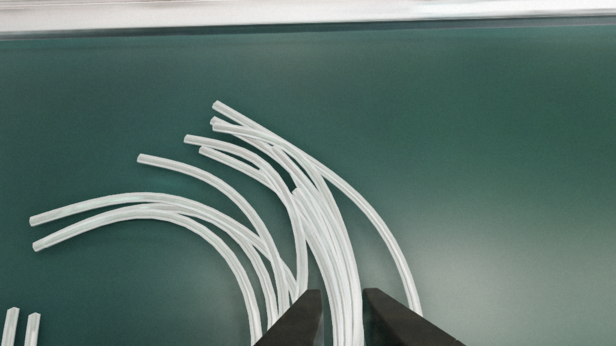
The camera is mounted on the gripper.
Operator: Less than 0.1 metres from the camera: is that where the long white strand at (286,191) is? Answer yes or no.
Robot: No
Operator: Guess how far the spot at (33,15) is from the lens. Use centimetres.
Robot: 23.5 centimetres
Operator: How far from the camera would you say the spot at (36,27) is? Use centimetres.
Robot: 23.1 centimetres
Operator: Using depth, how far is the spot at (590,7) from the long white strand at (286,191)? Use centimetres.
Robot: 21.3 centimetres
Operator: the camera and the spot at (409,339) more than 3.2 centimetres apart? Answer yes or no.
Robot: Yes
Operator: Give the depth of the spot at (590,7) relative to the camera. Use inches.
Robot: 9.0 inches
